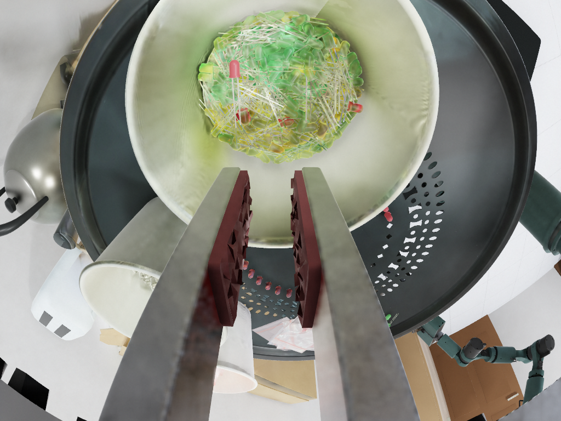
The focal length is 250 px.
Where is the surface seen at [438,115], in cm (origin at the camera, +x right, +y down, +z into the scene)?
(11.5, -7.0, 15.3)

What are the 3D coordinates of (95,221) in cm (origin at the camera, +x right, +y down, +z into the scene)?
(-18.3, 1.1, 20.6)

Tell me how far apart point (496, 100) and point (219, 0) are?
20.9 cm

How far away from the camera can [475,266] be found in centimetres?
24.8

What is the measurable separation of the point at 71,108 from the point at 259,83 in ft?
0.48

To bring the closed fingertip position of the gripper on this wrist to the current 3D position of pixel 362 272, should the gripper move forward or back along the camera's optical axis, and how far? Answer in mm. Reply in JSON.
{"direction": "back", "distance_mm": 40}

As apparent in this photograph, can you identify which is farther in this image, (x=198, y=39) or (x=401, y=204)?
(x=401, y=204)

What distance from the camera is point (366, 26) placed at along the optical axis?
0.260ft

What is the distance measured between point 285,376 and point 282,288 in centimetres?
64.9

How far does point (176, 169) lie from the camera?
9.9cm

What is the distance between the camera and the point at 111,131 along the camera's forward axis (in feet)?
0.52

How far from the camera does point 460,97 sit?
0.470 feet

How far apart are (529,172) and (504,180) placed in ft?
0.10

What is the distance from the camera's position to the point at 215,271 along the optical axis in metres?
0.04

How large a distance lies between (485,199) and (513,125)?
0.08 metres

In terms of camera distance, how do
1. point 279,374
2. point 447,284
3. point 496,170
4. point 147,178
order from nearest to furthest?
point 147,178 → point 496,170 → point 447,284 → point 279,374

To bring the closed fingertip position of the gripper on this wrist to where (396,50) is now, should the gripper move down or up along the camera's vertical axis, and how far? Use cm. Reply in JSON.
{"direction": "up", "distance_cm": 5.5}

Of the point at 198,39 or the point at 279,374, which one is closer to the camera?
the point at 198,39

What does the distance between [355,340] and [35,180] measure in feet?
1.59

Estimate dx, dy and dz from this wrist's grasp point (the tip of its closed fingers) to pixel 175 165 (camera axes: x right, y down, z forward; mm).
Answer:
(-41, -14, 24)

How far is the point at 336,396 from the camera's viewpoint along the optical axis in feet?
0.07

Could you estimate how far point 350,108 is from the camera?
120mm

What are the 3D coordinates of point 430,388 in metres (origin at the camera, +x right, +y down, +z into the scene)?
(0.983, 1.166, 1.170)

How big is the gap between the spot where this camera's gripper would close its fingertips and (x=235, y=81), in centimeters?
8.0

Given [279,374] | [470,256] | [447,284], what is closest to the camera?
[470,256]

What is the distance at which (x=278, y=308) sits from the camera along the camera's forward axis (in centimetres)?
28.0

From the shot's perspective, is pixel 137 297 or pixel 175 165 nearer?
pixel 175 165
